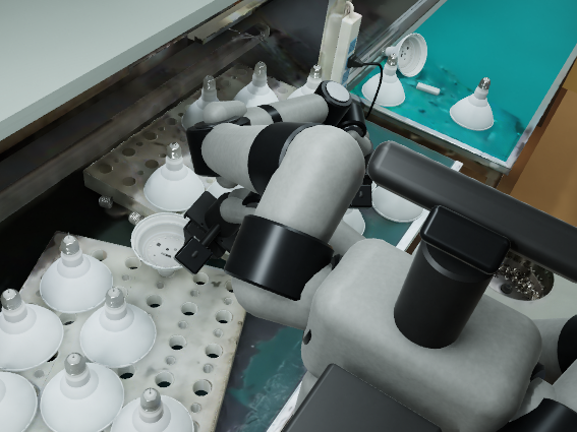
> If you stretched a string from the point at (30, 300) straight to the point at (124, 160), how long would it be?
Somewhere around 38.4 centimetres.
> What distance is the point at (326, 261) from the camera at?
The point at (326, 261) sits about 59.5 centimetres away.
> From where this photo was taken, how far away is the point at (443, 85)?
The point at (443, 85) sits about 177.1 centimetres away.
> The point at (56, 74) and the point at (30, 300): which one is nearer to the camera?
Going with the point at (56, 74).
